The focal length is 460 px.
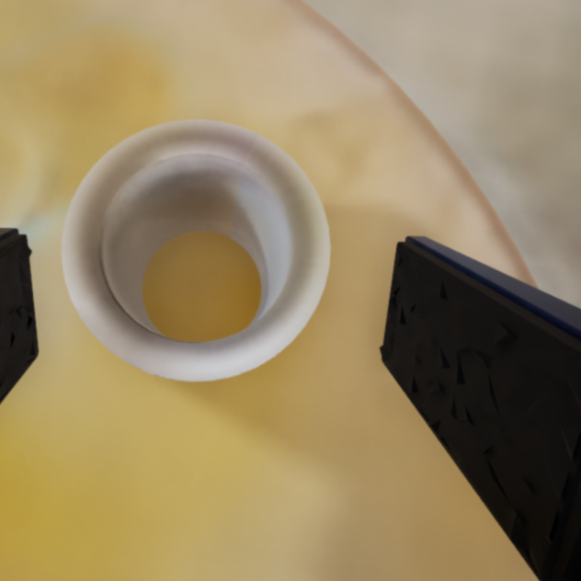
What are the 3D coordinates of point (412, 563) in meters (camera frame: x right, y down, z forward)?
(0.027, 0.063, 0.116)

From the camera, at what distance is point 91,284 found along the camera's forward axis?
0.07 meters

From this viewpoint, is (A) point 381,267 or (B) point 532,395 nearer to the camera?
(B) point 532,395

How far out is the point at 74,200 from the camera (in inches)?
2.65

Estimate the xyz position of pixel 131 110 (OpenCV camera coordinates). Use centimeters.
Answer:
(-4.4, -5.0, 11.9)

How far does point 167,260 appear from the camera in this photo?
0.12 m

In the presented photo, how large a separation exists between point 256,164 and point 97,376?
0.07m

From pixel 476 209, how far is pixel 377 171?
28mm

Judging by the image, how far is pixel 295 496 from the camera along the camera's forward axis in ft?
0.37

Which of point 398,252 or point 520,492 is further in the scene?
point 398,252

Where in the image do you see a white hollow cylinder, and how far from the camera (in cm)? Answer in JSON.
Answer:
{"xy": [288, 210], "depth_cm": 7.4}

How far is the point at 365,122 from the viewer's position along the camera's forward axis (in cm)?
13.1

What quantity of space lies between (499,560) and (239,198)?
0.10 meters

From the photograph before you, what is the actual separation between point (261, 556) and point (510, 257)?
9.8cm

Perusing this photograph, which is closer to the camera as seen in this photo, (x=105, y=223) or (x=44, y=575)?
(x=105, y=223)

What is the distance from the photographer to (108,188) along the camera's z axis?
0.07m

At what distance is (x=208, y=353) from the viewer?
6.8cm

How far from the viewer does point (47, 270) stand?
109 millimetres
